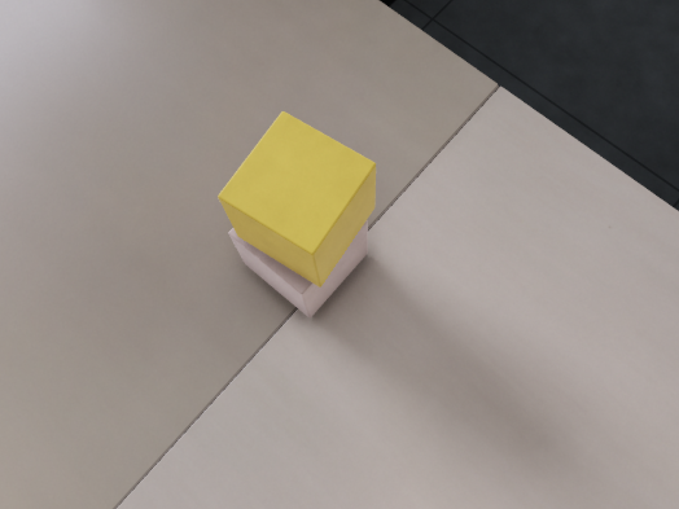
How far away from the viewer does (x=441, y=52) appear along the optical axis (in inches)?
20.38

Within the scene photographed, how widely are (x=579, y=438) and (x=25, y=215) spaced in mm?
401

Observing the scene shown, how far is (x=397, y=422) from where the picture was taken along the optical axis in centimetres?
43.2

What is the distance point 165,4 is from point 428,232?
0.279 m

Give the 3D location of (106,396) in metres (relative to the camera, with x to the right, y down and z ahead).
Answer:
(-0.149, 0.092, 0.444)

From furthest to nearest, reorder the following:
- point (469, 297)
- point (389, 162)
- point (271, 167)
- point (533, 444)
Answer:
point (389, 162)
point (469, 297)
point (533, 444)
point (271, 167)

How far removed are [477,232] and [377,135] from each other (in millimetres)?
101

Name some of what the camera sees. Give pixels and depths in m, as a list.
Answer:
- yellow cube (325, 183): 0.355 m
- pale pinkish cube (302, 293): 0.399 m

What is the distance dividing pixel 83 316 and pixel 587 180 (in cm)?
35.7

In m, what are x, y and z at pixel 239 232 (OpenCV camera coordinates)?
(-0.058, -0.013, 0.399)

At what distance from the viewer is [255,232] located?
373 millimetres

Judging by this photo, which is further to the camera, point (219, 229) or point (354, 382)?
point (219, 229)

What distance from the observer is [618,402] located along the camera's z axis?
43.1 cm

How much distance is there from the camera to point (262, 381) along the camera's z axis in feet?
1.455

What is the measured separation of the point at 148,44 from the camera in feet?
1.739

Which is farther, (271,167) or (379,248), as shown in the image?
(379,248)

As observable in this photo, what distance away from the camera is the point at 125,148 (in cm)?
50.2

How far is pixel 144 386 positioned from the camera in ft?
1.461
